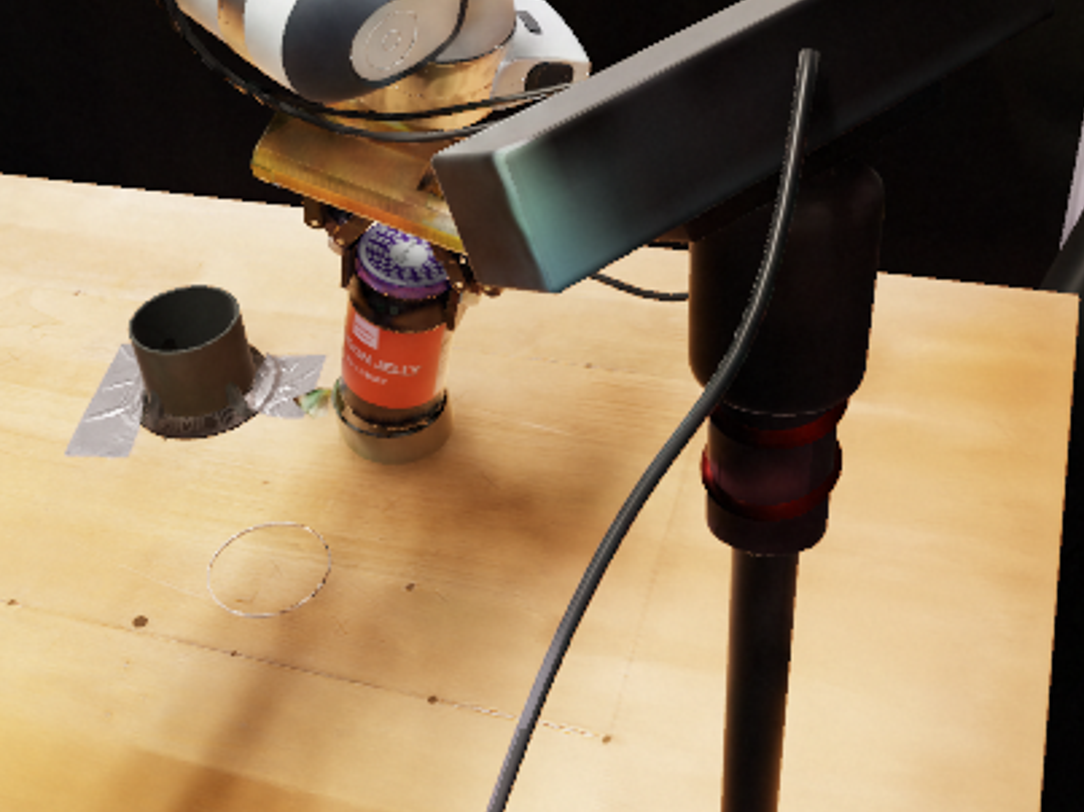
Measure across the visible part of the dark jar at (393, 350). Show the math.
True size ≈ 6.9 cm
Edge pixels: (342, 346), (448, 356)
Size in pixels = √((448 − 342)² + (356 − 346)²) = 106 px
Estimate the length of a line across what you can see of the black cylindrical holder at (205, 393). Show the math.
True size ≈ 11.2 cm
Edge pixels: (170, 290), (201, 437)
Size in pixels = √((201 − 170)² + (437 − 290)²) = 150 px
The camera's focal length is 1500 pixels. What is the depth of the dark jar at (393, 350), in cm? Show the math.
Depth = focal length × true size / size in pixels = 1500 × 6.9 / 106 = 97.6 cm
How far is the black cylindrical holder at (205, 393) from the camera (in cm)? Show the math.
Depth = focal length × true size / size in pixels = 1500 × 11.2 / 150 = 112.0 cm
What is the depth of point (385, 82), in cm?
71.0
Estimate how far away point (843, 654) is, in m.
0.842
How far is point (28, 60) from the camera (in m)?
1.629
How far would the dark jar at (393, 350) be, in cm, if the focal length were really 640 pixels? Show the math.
Depth = focal length × true size / size in pixels = 640 × 6.9 / 106 = 41.7 cm
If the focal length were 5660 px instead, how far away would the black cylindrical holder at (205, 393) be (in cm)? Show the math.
Depth = focal length × true size / size in pixels = 5660 × 11.2 / 150 = 422.6 cm
